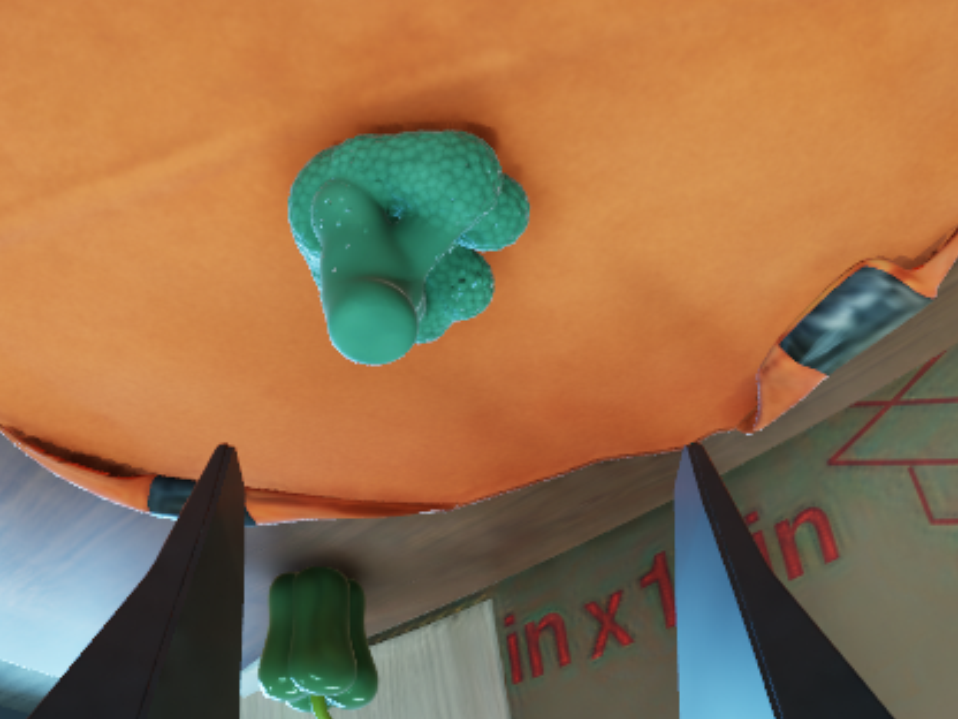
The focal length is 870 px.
Side to side, the width of the green broccoli at (x=408, y=275) is about 4.9 cm.
For the green bell pepper at (x=321, y=623) versus the green broccoli at (x=408, y=275), the deeper object is the green bell pepper.
The estimated distance from the green broccoli at (x=408, y=275) to the green bell pepper at (x=321, y=623) is 20.7 cm.
